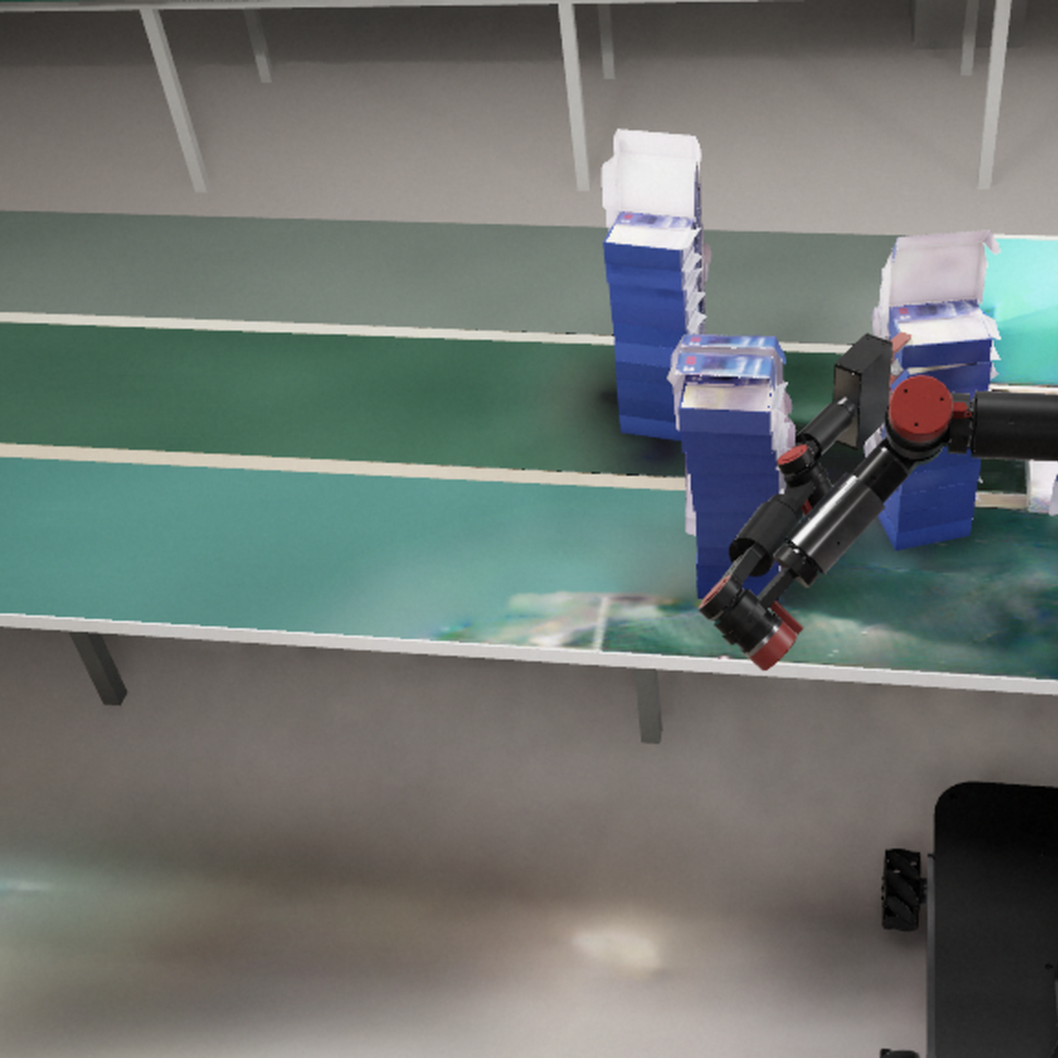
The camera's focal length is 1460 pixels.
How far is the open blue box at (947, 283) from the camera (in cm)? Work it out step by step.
Real size ≈ 15.1 cm
Endpoints: (883, 289), (984, 280)
Size in pixels = √((984 − 883)² + (289 − 280)²) = 101 px
Distance from the camera = focal length × real size / size in pixels = 1460 × 15.1 / 101 = 218.3 cm
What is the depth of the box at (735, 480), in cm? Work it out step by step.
Real size ≈ 13.3 cm
Endpoints: (690, 483), (778, 479)
Size in pixels = √((778 − 690)² + (483 − 479)²) = 88 px
Distance from the camera = focal length × real size / size in pixels = 1460 × 13.3 / 88 = 220.7 cm
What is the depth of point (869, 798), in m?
2.982
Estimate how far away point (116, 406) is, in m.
2.863
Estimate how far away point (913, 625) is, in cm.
234.1
